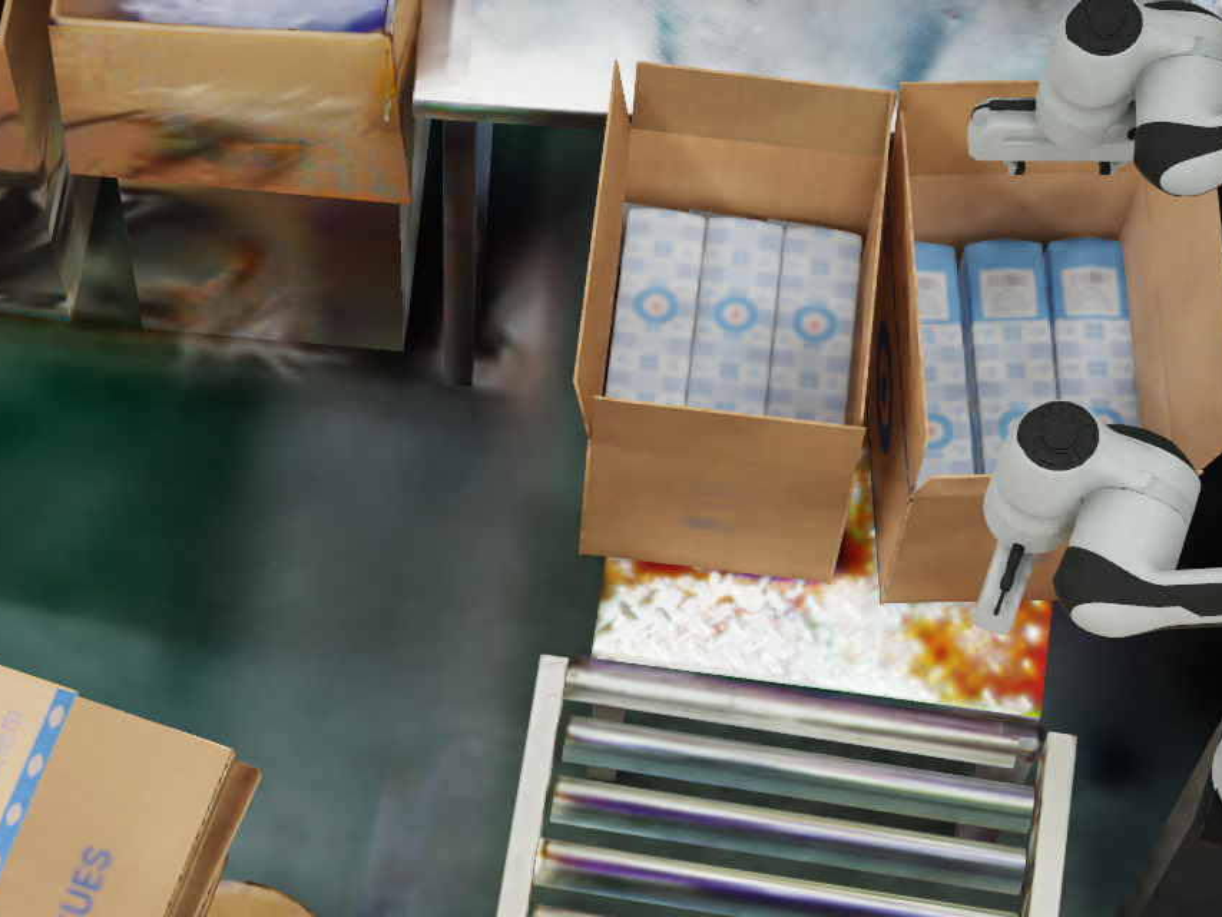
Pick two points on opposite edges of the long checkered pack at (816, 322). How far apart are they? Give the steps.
Physical size ≈ 8.8 cm
Edges: (775, 319), (855, 326)
Size in the image = √((855 - 775)² + (326 - 319)²) = 80 px
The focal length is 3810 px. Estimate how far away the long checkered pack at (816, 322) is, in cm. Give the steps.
Depth = focal length × physical size / size in the image = 3810 × 8.8 / 80 = 419.1 cm
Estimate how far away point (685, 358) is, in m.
4.177
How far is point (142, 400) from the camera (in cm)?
483.6
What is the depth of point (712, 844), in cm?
415.0
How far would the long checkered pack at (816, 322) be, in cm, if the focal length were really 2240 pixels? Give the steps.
Depth = focal length × physical size / size in the image = 2240 × 8.8 / 80 = 246.4 cm
